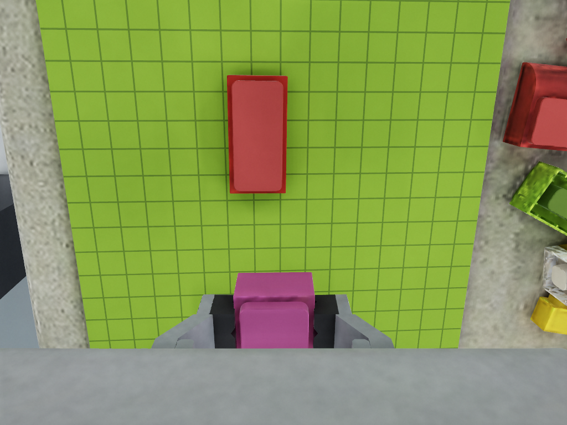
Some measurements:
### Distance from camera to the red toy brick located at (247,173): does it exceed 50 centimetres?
No.

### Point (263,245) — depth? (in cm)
Roughly 27.7 centimetres.

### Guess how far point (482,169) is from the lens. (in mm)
Roughly 271 millimetres.

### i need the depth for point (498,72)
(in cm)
Roughly 25.3 centimetres.

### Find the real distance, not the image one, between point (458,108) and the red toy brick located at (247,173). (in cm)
Roughly 13.1 centimetres.

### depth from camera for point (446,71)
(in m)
Roughly 0.251 metres.

